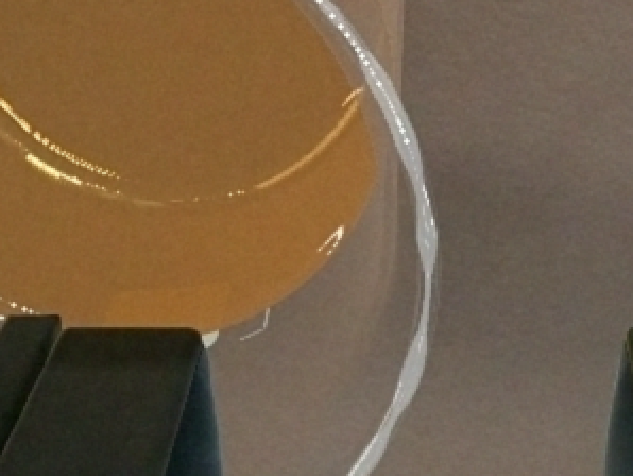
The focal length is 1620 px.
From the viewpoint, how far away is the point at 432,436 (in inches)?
10.37

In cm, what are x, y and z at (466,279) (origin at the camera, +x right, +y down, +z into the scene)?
(2.3, 0.6, 25.2)

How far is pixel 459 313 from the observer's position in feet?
0.834

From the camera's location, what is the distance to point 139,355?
0.387ft

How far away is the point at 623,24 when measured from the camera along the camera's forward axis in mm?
234

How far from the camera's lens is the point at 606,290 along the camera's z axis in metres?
0.251

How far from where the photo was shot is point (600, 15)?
234 millimetres

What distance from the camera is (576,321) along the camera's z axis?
25.4cm

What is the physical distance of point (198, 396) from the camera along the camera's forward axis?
0.116 metres

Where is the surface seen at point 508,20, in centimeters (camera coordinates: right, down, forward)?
(2.8, -3.2, 23.5)

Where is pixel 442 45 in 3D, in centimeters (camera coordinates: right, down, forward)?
(1.9, -2.8, 23.7)

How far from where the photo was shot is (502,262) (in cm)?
25.0
